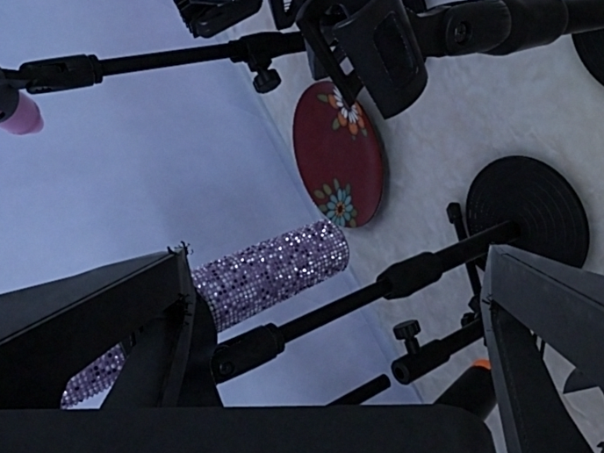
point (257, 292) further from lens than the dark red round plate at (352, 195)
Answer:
Nope.
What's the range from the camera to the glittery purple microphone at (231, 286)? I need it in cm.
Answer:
Around 30.5 centimetres.
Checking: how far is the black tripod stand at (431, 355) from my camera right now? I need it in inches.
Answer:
Around 15.6 inches.
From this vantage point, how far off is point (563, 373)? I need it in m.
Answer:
Around 0.474 metres.
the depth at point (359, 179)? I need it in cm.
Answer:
Around 62.8 centimetres.
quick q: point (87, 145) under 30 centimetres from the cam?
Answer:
Nope.
